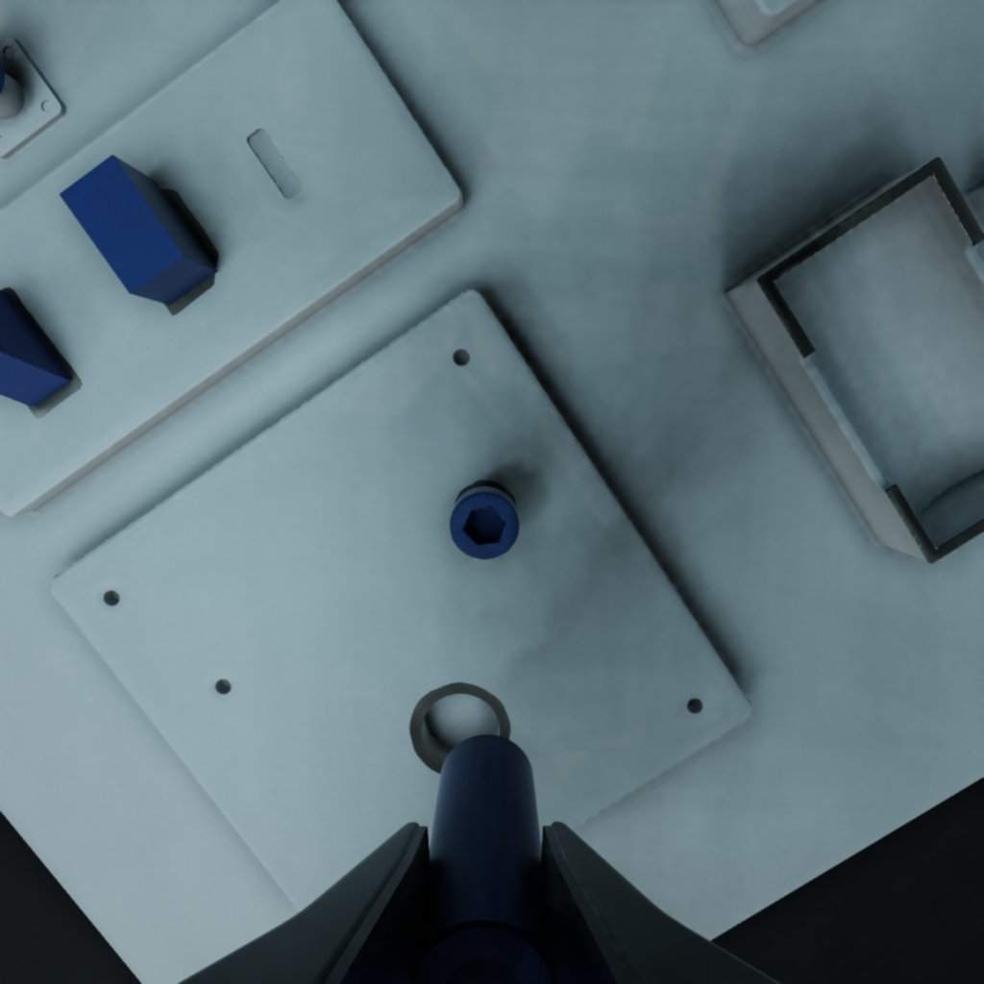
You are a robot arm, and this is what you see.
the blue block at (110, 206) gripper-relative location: Left 0.066 meters, up 0.069 meters, forward 0.076 meters
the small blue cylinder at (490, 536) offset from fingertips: Right 0.001 meters, up 0.013 meters, forward 0.057 meters
